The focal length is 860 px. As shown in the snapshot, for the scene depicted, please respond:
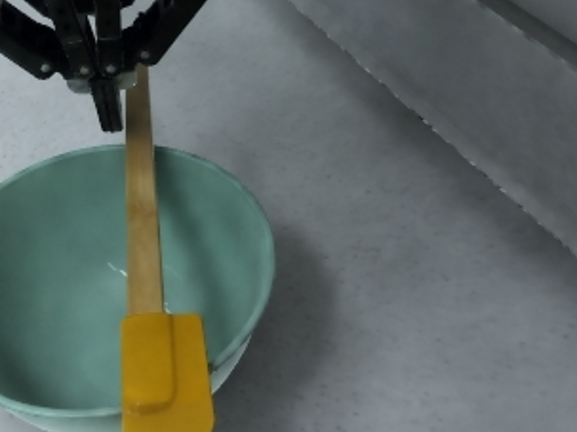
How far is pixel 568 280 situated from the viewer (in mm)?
501

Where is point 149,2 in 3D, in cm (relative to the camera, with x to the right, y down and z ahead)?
(-11.8, -18.2, 71.5)

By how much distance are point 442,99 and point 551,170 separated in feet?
0.323

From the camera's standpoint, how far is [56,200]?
0.462 meters

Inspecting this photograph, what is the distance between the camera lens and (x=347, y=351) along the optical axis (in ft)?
1.542

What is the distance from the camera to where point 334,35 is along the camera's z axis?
0.667 m

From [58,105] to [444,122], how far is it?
27.7 centimetres

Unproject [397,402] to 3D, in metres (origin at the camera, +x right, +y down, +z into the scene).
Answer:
(0.053, 0.093, 0.449)

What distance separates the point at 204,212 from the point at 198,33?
0.868ft

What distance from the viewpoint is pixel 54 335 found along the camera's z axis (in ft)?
1.516

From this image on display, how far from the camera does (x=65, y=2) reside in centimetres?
37.4

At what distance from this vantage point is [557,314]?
1.590 feet

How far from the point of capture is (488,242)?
52.1cm

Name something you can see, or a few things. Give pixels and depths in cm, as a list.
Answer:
- orange spatula [155, 396]: 34.0 cm
